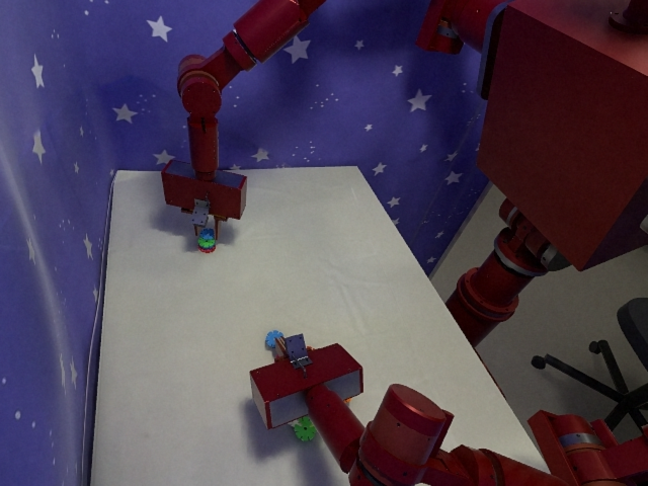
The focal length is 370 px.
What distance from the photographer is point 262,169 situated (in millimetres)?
989

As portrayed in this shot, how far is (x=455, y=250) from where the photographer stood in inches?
81.10

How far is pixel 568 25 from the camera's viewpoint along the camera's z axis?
1.480 ft

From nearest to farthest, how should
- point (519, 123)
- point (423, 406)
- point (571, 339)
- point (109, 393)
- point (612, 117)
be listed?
1. point (423, 406)
2. point (612, 117)
3. point (109, 393)
4. point (519, 123)
5. point (571, 339)

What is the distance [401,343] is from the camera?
2.285 feet

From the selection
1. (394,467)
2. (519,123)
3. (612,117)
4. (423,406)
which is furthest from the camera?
(519,123)

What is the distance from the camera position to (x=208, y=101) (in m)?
0.55

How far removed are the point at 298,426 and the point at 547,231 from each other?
0.51 metres

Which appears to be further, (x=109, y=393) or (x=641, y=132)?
(x=109, y=393)

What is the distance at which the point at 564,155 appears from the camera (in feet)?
1.68

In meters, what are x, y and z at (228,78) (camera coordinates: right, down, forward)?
(-0.150, -0.258, 0.572)

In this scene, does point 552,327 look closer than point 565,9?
No

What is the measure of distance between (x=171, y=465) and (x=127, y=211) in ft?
1.72

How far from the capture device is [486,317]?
845 millimetres

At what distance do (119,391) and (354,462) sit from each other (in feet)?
1.24

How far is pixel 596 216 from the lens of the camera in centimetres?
49.9

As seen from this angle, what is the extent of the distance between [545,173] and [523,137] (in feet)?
0.22

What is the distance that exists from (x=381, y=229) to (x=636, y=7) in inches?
23.35

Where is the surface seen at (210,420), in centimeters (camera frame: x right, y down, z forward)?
(-16.9, 26.3, 54.0)

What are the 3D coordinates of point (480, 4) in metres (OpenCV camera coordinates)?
(0.274, -0.418, 0.640)

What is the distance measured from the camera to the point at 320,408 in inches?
17.21

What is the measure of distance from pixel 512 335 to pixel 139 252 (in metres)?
1.65

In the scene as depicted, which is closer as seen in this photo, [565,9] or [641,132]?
[641,132]
